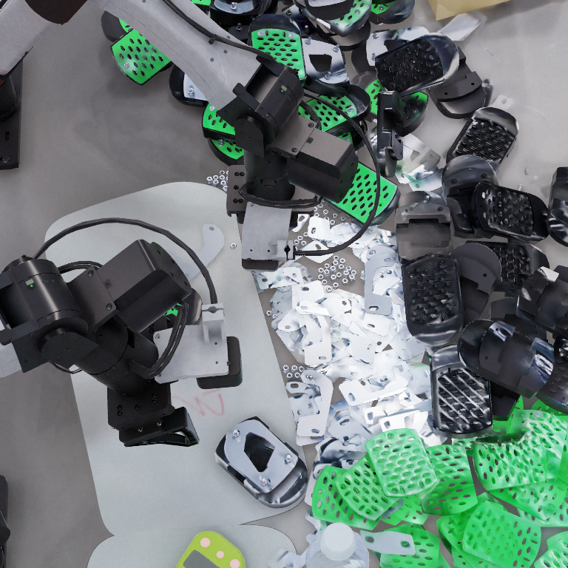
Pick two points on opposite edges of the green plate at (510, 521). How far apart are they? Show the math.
True size ≈ 8.0 cm
Edges: (466, 523), (536, 553)
Apparent size = sqrt((536 - 466)^2 + (553 - 523)^2) = 76 px
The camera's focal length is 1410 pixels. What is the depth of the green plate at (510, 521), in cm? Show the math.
Distance from the camera = focal length * true size / apparent size = 1410 * 8.0 / 76 = 148.4 cm
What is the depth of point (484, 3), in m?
1.90
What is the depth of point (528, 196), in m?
1.72
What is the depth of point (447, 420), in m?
1.56
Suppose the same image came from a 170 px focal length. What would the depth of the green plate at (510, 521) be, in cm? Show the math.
Distance from the camera = focal length * true size / apparent size = 170 * 8.0 / 76 = 17.9 cm
